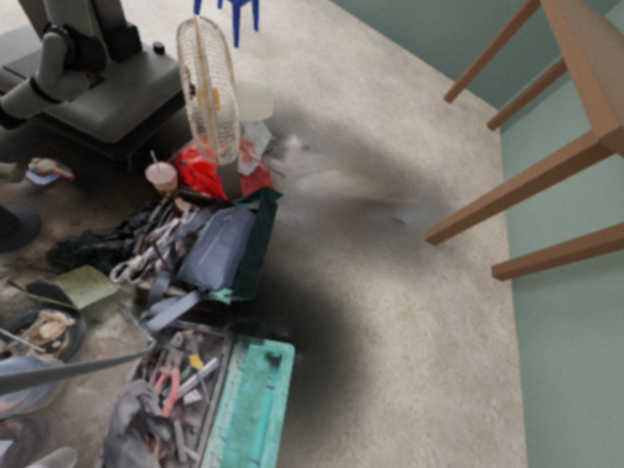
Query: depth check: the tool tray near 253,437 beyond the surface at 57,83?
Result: yes
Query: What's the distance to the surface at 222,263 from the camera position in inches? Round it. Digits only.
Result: 28
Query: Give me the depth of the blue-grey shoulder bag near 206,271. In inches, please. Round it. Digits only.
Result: 27
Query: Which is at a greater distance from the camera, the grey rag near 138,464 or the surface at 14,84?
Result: surface at 14,84
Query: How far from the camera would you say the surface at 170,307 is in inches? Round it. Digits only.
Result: 26
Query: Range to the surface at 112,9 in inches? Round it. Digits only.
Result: 33
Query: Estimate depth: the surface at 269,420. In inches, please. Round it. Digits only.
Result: 29
